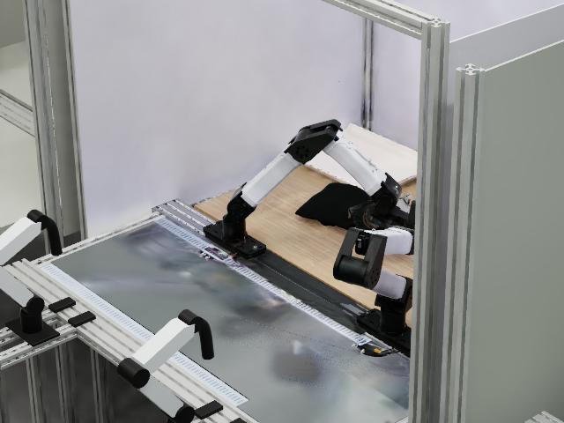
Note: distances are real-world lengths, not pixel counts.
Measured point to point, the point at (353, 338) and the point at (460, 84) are 4 feet apart.
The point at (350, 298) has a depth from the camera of 13 feet.
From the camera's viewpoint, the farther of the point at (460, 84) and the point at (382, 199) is the point at (382, 199).
